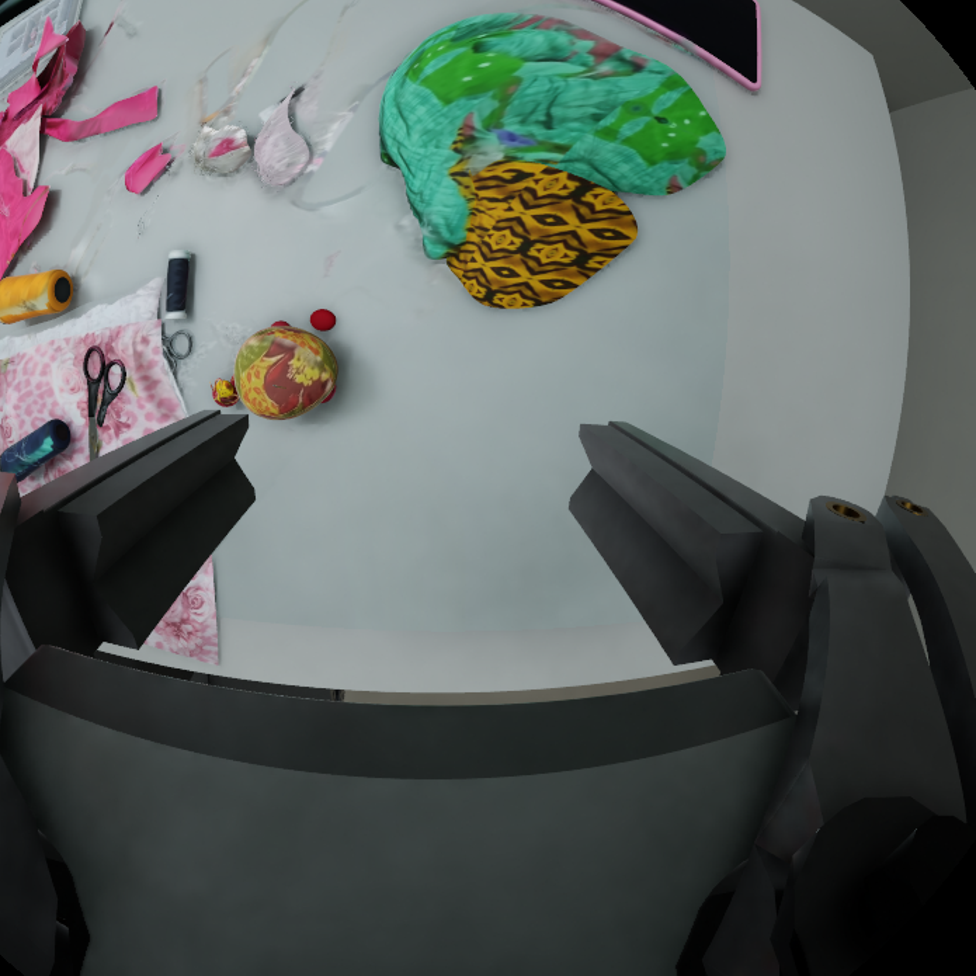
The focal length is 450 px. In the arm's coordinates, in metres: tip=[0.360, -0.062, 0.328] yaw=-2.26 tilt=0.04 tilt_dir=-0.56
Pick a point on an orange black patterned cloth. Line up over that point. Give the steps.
Orange black patterned cloth: pixel (542, 249)
Spot straight below the gripper: (421, 371)
Gap right in the picture ~ 0.089 m
Gap up in the picture ~ 0.102 m
Picture right, in the arm's axes = (cos(yaw), sin(yaw)) = (cos(-2.26), sin(-2.26)) = (-0.636, -0.772)
Picture up, in the arm's axes = (-sin(yaw), cos(yaw)) = (0.772, -0.636)
Move = gap right * picture right + gap up * picture up = 0.089 * (-0.636, -0.772) + 0.102 * (0.772, -0.636) = (0.022, -0.134) m
New position = tip + move = (0.360, -0.062) + (0.022, -0.134) = (0.382, -0.196) m
Distance to move = sqrt(0.022**2 + (-0.134)**2) = 0.136 m
Already lined up (within 0.02 m)? 0.136 >= 0.02, so no
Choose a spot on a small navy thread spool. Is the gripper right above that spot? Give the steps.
Small navy thread spool: pixel (179, 308)
Spot straight below the gripper: (421, 371)
Gap right in the picture ~ -0.203 m
Gap up in the picture ~ 0.056 m
Picture right, in the arm's axes = (cos(yaw), sin(yaw)) = (cos(-2.26), sin(-2.26)) = (-0.636, -0.772)
Picture up, in the arm's axes = (-sin(yaw), cos(yaw)) = (0.772, -0.636)
Move = gap right * picture right + gap up * picture up = -0.203 * (-0.636, -0.772) + 0.056 * (0.772, -0.636) = (0.172, 0.121) m
New position = tip + move = (0.360, -0.062) + (0.172, 0.121) = (0.532, 0.059) m
Distance to move = sqrt(0.172**2 + 0.121**2) = 0.210 m
Lined up (within 0.02 m)? 0.210 >= 0.02, so no
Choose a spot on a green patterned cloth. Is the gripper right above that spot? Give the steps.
Green patterned cloth: pixel (527, 82)
Spot straight below the gripper: (421, 371)
Gap right in the picture ~ 0.071 m
Gap up in the picture ~ 0.238 m
Picture right, in the arm's axes = (cos(yaw), sin(yaw)) = (cos(-2.26), sin(-2.26)) = (-0.636, -0.772)
Picture up, in the arm's axes = (-sin(yaw), cos(yaw)) = (0.772, -0.636)
Move = gap right * picture right + gap up * picture up = 0.071 * (-0.636, -0.772) + 0.238 * (0.772, -0.636) = (0.139, -0.206) m
New position = tip + move = (0.360, -0.062) + (0.139, -0.206) = (0.499, -0.268) m
Distance to move = sqrt(0.139**2 + (-0.206)**2) = 0.249 m
Lined up (within 0.02 m)? 0.249 >= 0.02, so no
